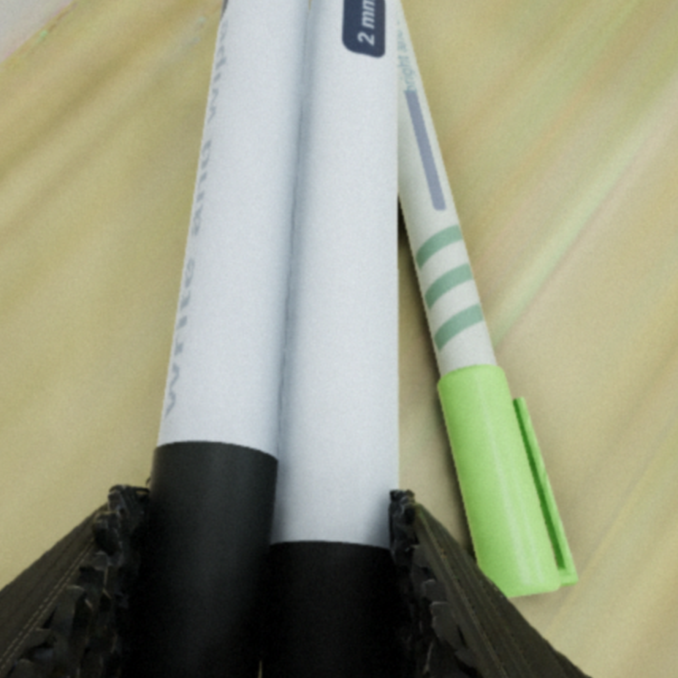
**Question:** How far is the surface at (x=209, y=162) laterally from where the fingertips are? Give it in centimeters. Just the number. Count right as positive.
**Answer:** -1.1

**Question:** If the gripper were to line up with the surface at (x=583, y=436), would it shift left or right?
**Answer:** right

**Question:** Suppose you drive the end effector forward by 10 centimeters. Would you still come up short of the black white marker at pixel (x=273, y=18)?
**Answer:** No.

**Question:** What advance is still needed to bring the fingertips level with the surface at (x=583, y=436)? Give it in centimeters. Just the number.
**Answer:** 4.0

